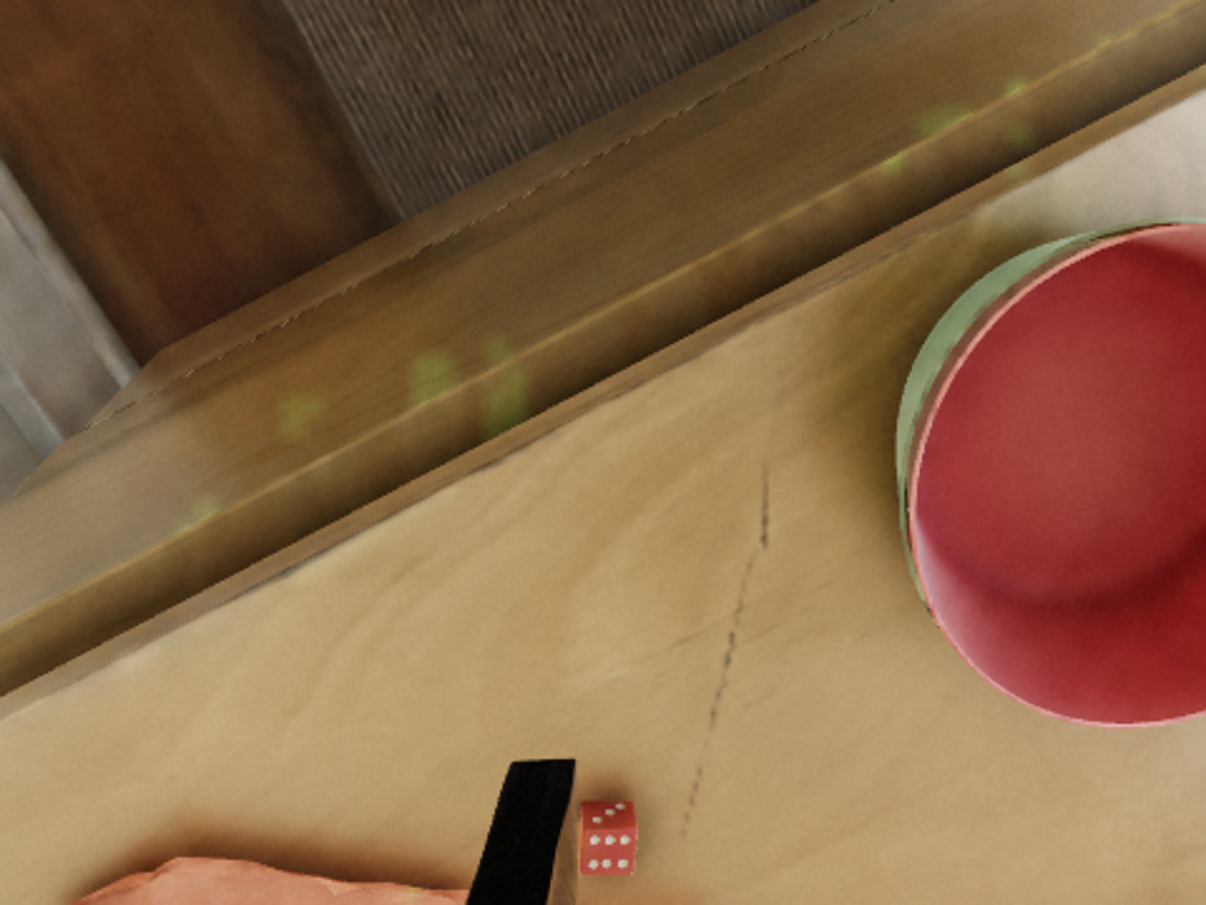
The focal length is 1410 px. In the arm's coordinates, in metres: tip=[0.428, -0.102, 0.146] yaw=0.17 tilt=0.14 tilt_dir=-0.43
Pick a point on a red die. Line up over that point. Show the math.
Red die: pixel (606, 848)
Spot straight below the gripper: (711, 377)
Error right in the image ≈ -0.028 m
Error up in the image ≈ -0.123 m
Image right, in the arm's axes = (cos(yaw), sin(yaw)) = (cos(0.17), sin(0.17)) = (0.986, 0.169)
Image up, in the arm's axes = (-sin(yaw), cos(yaw)) = (-0.169, 0.986)
Move = error right · image right + error up · image up = -0.028 · (0.986, 0.169) + (-0.123) · (-0.169, 0.986) = (-0.007, -0.126) m
Goal = tip + move = (0.428, -0.102) + (-0.007, -0.126) = (0.421, -0.228) m
Length of the move = √((-0.007)² + (-0.126)²) = 0.126 m
Lined up already (within 0.02 m)? 0.126 ≥ 0.02, so no
